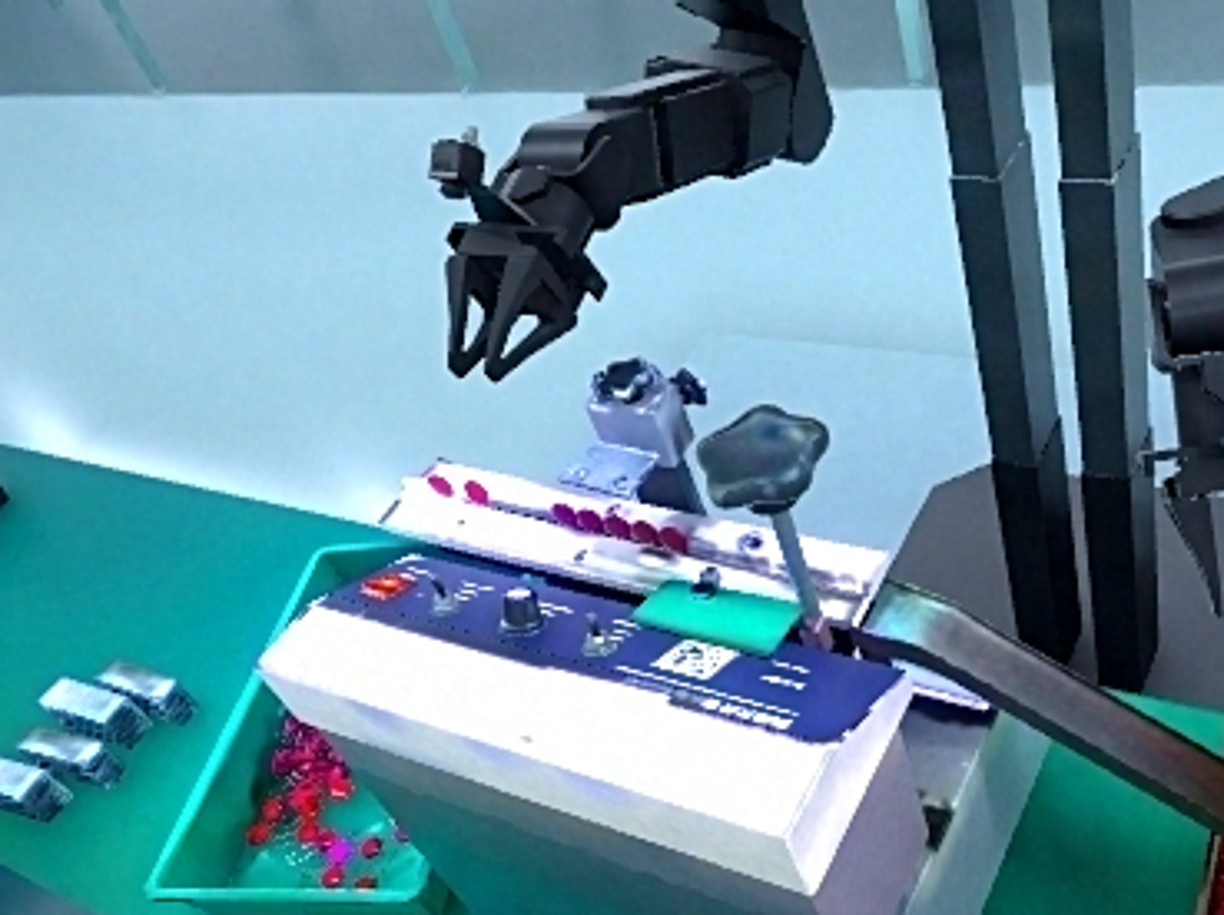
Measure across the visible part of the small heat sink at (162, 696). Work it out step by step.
Actual size: about 9.8 cm
Edges: (103, 667), (195, 713)
Apparent size = sqrt((195 - 103)^2 + (713 - 667)^2) = 103 px
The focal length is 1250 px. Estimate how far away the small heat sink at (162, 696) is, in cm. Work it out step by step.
Distance = focal length * actual size / apparent size = 1250 * 9.8 / 103 = 118.9 cm
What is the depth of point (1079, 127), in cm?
97.3
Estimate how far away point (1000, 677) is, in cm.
69.2
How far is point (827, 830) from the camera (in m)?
0.580
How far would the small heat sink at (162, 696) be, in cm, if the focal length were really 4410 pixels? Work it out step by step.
Distance = focal length * actual size / apparent size = 4410 * 9.8 / 103 = 419.6 cm
